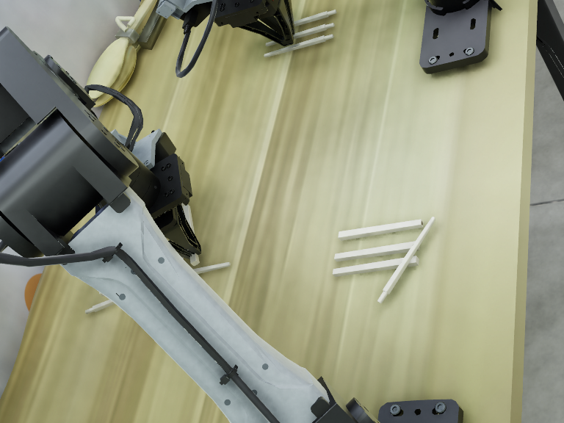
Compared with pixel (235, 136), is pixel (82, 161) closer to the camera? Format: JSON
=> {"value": true}
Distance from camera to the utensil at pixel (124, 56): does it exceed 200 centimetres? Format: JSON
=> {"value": false}
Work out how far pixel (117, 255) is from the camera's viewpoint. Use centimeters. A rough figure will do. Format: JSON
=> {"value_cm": 60}
